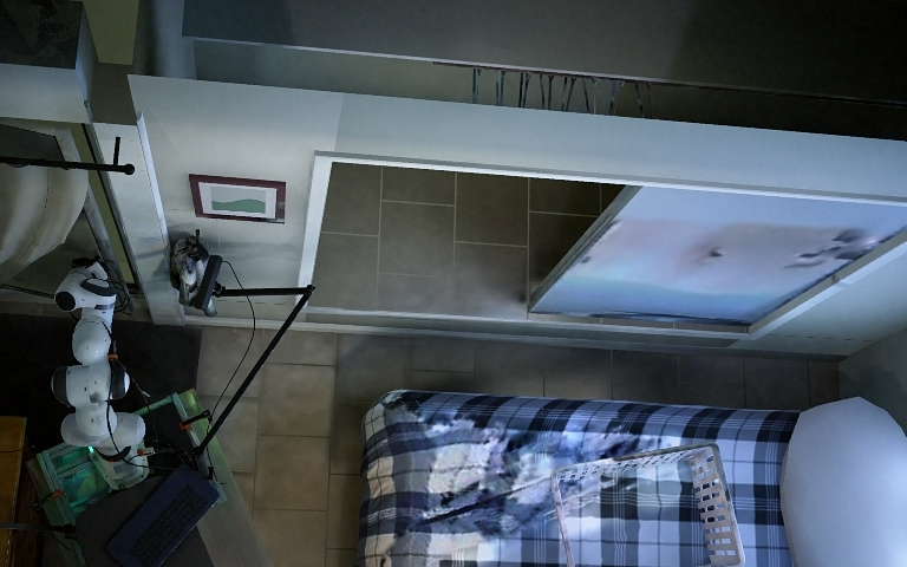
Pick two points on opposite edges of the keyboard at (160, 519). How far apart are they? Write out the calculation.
Actual size ≈ 17.1 cm
Edges: (143, 504), (182, 539)
Size in pixels = √((182 - 143)² + (539 - 504)²) = 52 px
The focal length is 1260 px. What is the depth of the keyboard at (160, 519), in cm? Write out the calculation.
Distance = focal length × actual size / size in pixels = 1260 × 17.1 / 52 = 414.3 cm
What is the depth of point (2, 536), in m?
4.091
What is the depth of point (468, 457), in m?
4.529
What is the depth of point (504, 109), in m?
3.064
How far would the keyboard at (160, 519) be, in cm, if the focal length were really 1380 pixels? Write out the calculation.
Distance = focal length × actual size / size in pixels = 1380 × 17.1 / 52 = 453.8 cm
